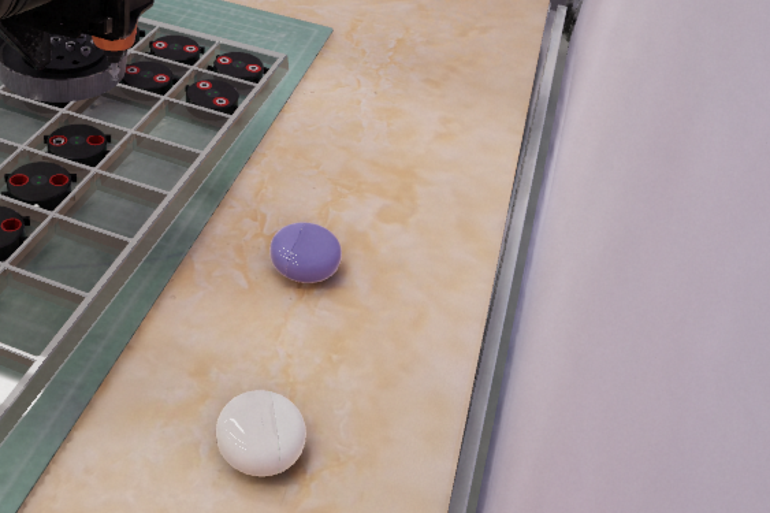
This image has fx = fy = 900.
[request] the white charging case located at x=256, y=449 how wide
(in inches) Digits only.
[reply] 1.9
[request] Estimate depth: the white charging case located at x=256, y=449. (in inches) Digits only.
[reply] 18.9
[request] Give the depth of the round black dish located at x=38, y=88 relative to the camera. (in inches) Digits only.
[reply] 28.2
